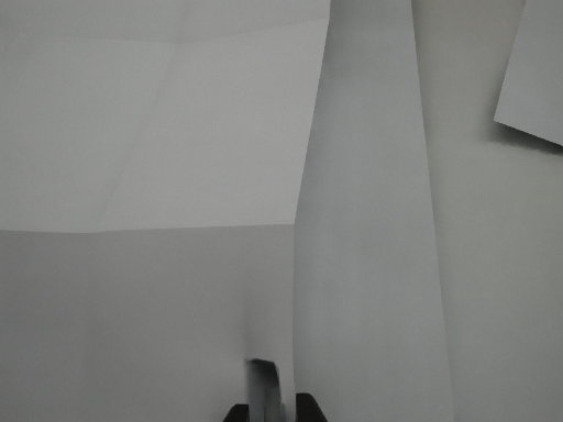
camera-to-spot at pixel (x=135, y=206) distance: 0.13 meters
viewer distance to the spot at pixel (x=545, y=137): 0.18 meters
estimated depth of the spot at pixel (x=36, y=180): 0.14 meters
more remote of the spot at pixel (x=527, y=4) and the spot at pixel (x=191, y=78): The spot at pixel (x=527, y=4)
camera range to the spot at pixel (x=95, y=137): 0.15 meters
